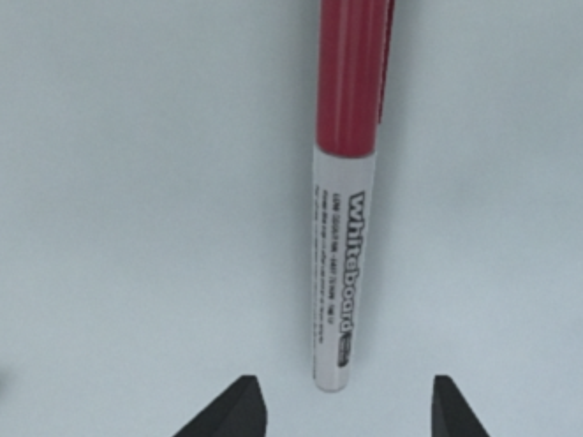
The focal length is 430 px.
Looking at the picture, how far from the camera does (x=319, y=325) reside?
150mm

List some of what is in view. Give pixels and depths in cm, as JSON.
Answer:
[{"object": "white marker", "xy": [332, 249], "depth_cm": 13.0}]

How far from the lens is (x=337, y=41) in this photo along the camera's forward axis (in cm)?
10.3

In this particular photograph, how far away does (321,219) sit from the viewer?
127 mm

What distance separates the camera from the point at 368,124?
0.111 metres

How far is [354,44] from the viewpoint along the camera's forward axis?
0.334 ft

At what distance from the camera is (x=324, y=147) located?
0.116 metres
